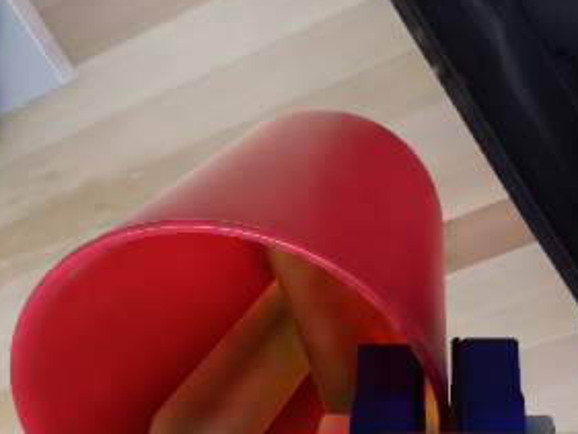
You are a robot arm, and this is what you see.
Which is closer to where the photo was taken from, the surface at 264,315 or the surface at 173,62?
surface at 264,315

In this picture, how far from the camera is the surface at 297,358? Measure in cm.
20.0

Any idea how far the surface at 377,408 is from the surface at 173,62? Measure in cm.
40.7

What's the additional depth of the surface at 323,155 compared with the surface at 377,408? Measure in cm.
3.6

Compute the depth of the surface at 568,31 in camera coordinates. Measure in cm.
45.4

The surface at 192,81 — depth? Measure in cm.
53.2

